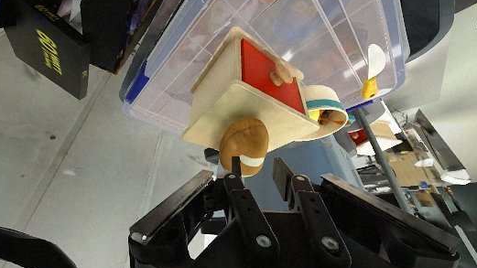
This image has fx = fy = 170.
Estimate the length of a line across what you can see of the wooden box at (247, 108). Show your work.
Physical size ≈ 19.0 cm
Edges: (198, 75), (294, 140)
Apparent size = √((294 − 198)² + (140 − 75)²) = 116 px
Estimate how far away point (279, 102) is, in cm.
20.0
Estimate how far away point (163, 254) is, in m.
0.067
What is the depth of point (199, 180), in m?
0.106
